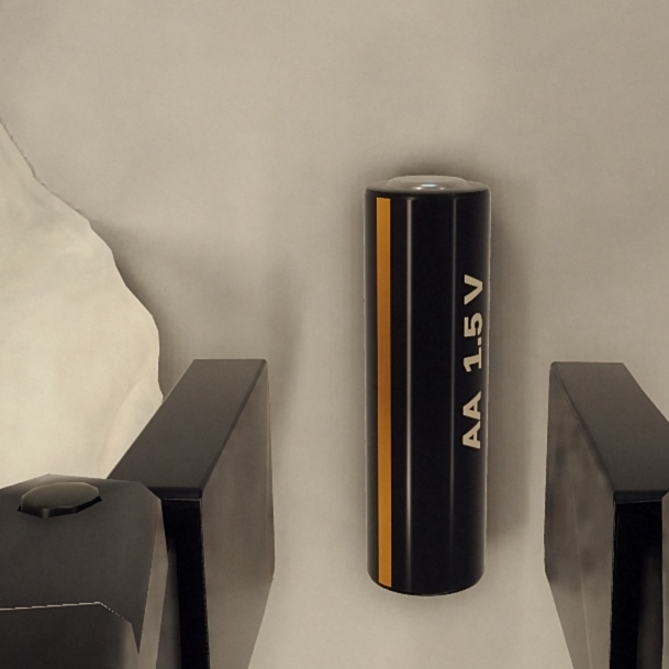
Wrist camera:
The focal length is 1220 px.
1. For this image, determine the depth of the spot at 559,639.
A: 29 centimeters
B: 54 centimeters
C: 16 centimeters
C
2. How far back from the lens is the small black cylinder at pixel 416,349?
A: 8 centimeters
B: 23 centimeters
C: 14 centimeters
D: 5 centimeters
C
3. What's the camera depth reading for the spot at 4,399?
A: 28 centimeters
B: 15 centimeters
B
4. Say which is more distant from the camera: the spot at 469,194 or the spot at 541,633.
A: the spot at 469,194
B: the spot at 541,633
B
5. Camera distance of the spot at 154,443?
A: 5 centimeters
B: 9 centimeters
B
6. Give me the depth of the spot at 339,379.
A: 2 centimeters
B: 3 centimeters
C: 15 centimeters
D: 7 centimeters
C
